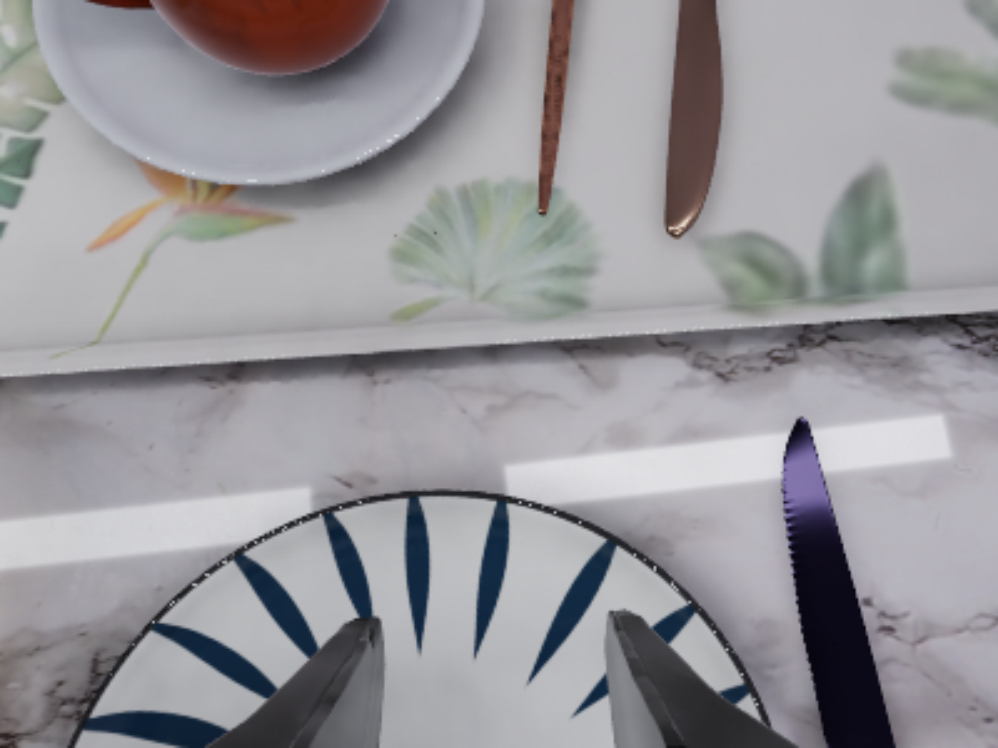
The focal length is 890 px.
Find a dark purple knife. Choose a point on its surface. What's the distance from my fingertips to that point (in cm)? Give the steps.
Where the fingertips would meet: at (492, 596), depth ≈ 13.5 cm
Dark purple knife: at (837, 632), depth ≈ 27.8 cm
Forward = object depth − fingertip depth = 27.8 − 13.5 = 14.3 cm
Right of the fingertips ≈ 9.9 cm
Down from the fingertips ≈ 4.9 cm
Distance = √(forward² + right² + down²) = √(14.3² + 9.9² + 4.9²) = 18.1 cm
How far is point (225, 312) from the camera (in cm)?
29.8
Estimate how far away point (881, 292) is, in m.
0.301
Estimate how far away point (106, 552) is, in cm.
28.4
